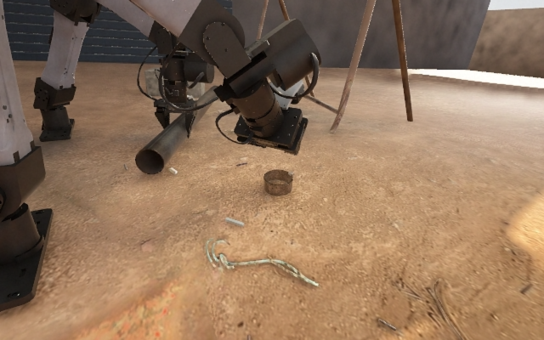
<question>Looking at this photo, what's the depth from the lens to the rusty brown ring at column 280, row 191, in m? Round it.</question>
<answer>0.54 m</answer>
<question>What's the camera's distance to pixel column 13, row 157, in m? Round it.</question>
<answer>0.31 m</answer>
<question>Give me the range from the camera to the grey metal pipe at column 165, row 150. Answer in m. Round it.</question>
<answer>0.58 m</answer>
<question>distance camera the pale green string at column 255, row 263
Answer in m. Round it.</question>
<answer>0.40 m</answer>
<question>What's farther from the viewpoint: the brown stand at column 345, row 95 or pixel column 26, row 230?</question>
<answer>The brown stand at column 345, row 95</answer>
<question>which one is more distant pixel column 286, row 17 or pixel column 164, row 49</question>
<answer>Pixel column 286, row 17</answer>
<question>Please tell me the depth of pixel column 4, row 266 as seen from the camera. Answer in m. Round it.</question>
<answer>0.35 m</answer>
